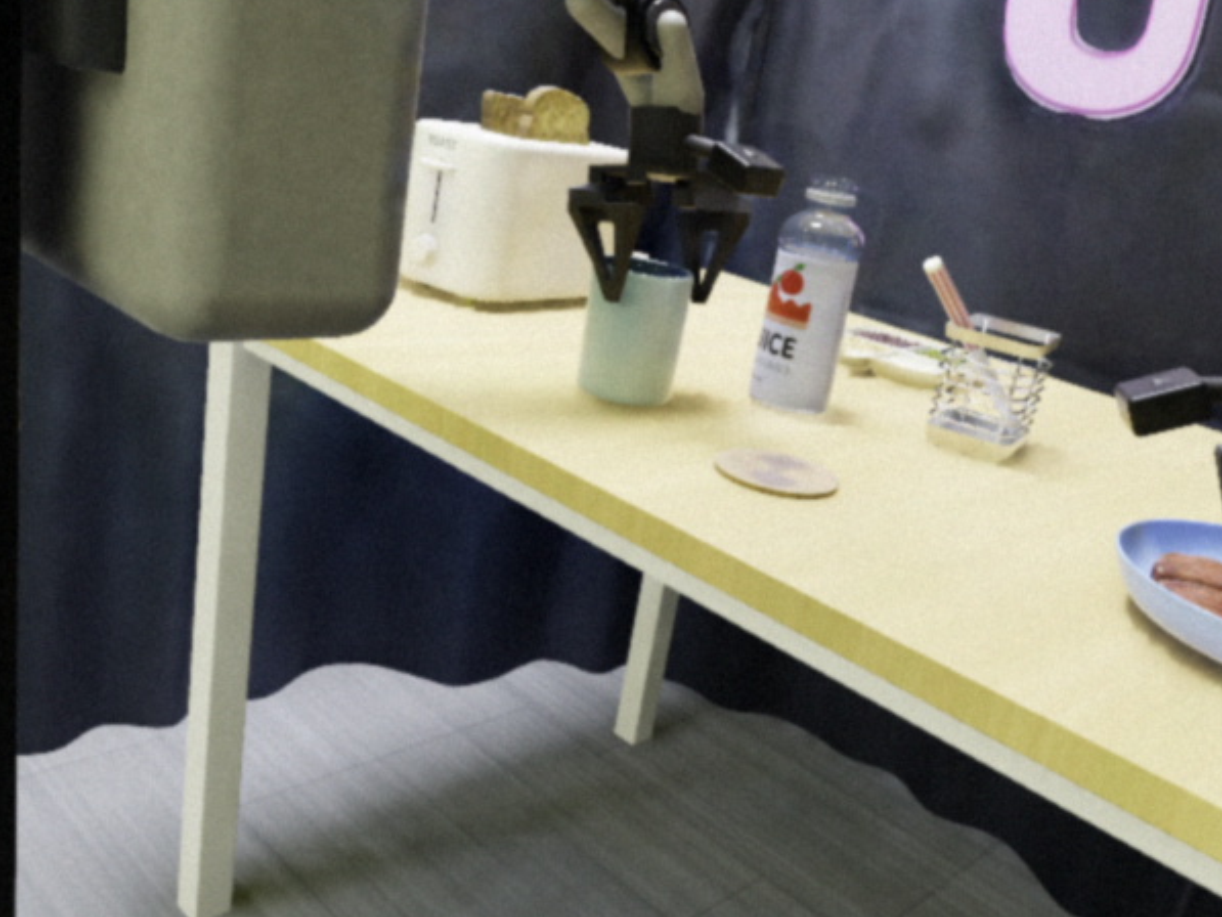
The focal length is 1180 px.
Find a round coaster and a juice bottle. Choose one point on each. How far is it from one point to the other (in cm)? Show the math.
Round coaster: pixel (782, 482), depth ≈ 80.0 cm
Juice bottle: pixel (815, 330), depth ≈ 97.1 cm
Offset in the image plane ≈ 12.8 cm
Depth offset = 97.1 − 80.0 = 17.1 cm
Distance = √(offset in the image plane² + depth offset²) = √(12.8² + 17.1²) = 21.4 cm
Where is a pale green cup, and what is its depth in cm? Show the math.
Pixel: (633, 371)
Edges: (583, 319), (681, 337)
Apparent size = √((681 − 583)² + (337 − 319)²) = 100 px
Real size ≈ 7.8 cm
Depth = focal length × real size / apparent size = 1180 × 7.8 / 100 = 92.0 cm
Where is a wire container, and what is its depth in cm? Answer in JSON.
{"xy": [956, 434], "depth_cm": 97.4}
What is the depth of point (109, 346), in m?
1.430
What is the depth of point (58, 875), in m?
1.337
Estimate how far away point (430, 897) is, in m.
1.413
